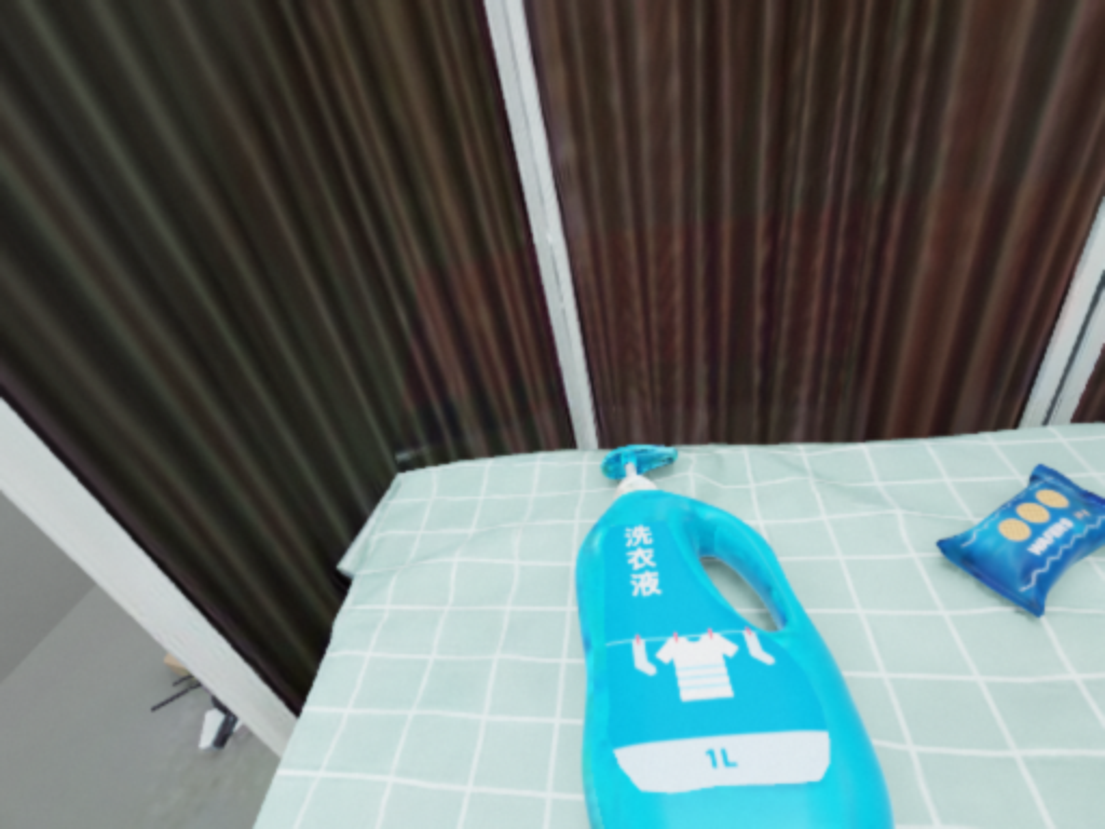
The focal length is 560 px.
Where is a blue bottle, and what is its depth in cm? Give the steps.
Pixel: (702, 681)
Edges: (585, 665), (835, 657)
Apparent size = √((835 - 585)² + (665 - 657)²) = 250 px
Physical size ≈ 12.9 cm
Depth = focal length × physical size / apparent size = 560 × 12.9 / 250 = 28.9 cm
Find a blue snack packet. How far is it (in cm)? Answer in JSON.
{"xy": [1052, 525], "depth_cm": 34.9}
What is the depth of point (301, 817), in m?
0.319
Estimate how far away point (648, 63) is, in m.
0.544
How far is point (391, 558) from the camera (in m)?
0.468
